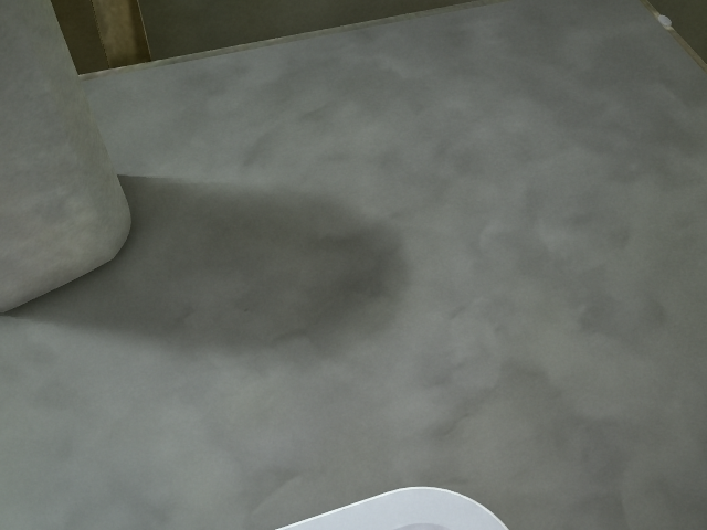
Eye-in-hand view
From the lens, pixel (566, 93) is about 56.0 cm away.
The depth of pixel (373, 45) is 59.9 cm.
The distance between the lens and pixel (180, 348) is 43.5 cm.
